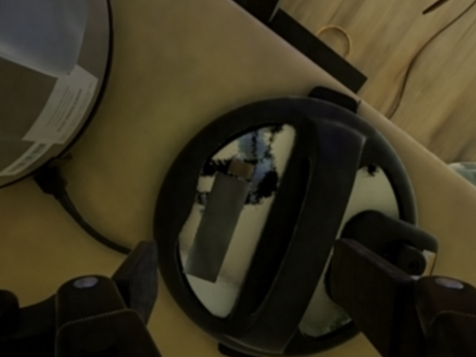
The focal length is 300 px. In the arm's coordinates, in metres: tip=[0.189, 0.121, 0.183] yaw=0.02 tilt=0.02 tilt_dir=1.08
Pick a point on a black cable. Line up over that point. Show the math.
Black cable: pixel (69, 206)
Where the gripper would land: (223, 200)
Error right in the image ≈ -0.142 m
Error up in the image ≈ -0.005 m
Image right, in the arm's axes = (cos(yaw), sin(yaw)) = (cos(0.02), sin(0.02)) = (1.000, 0.020)
Image up, in the arm's axes = (-sin(yaw), cos(yaw)) = (-0.020, 1.000)
Move = error right × image right + error up × image up = -0.142 × (1.000, 0.020) + (-0.005) × (-0.020, 1.000) = (-0.142, -0.008) m
Goal = tip + move = (0.189, 0.121) + (-0.142, -0.008) = (0.047, 0.113) m
Distance to move = √((-0.142)² + (-0.008)²) = 0.142 m
Lined up already (within 0.02 m)? 0.142 ≥ 0.02, so no
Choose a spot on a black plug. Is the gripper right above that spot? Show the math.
Black plug: pixel (57, 186)
Where the gripper would land: (223, 200)
Error right in the image ≈ -0.149 m
Error up in the image ≈ 0.014 m
Image right, in the arm's axes = (cos(yaw), sin(yaw)) = (cos(0.02), sin(0.02)) = (1.000, 0.020)
Image up, in the arm's axes = (-sin(yaw), cos(yaw)) = (-0.020, 1.000)
Move = error right × image right + error up × image up = -0.149 × (1.000, 0.020) + 0.014 × (-0.020, 1.000) = (-0.149, 0.011) m
Goal = tip + move = (0.189, 0.121) + (-0.149, 0.011) = (0.040, 0.132) m
Distance to move = √((-0.149)² + 0.011²) = 0.149 m
Lined up (within 0.02 m)? 0.149 ≥ 0.02, so no
